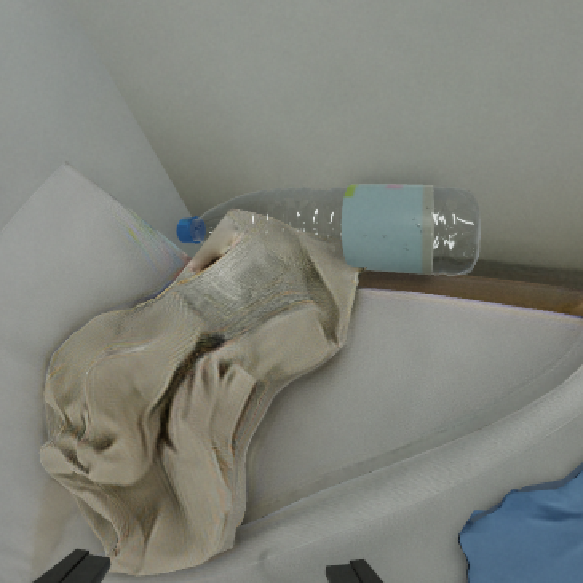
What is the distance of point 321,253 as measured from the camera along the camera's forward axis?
1.066 feet

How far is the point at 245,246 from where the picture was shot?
1.106 ft

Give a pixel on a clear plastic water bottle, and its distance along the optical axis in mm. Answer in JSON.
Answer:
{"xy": [380, 214], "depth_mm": 294}

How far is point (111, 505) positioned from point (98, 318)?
0.149 m

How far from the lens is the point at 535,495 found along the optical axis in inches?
6.11

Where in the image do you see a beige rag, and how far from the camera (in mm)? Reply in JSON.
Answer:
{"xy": [139, 435], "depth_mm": 191}

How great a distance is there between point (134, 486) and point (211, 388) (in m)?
0.078

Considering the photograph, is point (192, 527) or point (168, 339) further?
point (168, 339)

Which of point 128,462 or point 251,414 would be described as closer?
point 128,462

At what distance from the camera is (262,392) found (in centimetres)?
23.3

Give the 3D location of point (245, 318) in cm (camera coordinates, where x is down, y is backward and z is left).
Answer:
(1.9, -25.6, 3.3)

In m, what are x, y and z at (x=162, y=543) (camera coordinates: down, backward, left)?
(0.142, -0.163, 0.071)

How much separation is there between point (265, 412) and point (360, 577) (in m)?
0.172

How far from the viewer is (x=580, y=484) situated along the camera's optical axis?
14.8 centimetres

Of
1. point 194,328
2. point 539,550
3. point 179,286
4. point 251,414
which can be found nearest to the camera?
point 539,550

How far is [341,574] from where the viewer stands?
0.265 ft

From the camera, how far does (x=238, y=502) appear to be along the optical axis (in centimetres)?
19.0

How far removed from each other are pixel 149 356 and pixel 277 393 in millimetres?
95

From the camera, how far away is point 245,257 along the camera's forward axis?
0.326 meters
